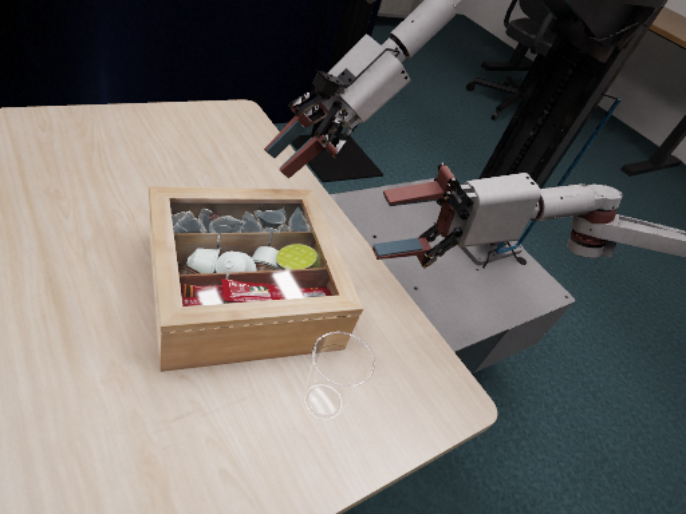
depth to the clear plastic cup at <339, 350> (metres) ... 0.57
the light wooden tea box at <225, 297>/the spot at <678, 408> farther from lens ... spot at <678, 408>
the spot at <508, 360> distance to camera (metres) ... 1.63
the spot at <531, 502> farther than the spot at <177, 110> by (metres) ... 0.34
